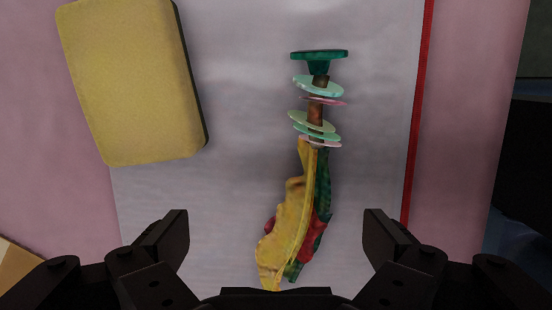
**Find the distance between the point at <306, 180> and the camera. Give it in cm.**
Around 21.1 centimetres

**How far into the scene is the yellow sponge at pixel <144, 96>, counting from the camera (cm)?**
Around 19.3 centimetres

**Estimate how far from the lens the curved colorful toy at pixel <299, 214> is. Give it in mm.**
Around 216 millimetres

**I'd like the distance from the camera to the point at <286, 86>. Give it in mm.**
Around 217 millimetres

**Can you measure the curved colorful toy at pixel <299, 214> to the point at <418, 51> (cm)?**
Around 14.4 centimetres

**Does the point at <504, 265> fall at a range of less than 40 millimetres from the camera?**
Nope

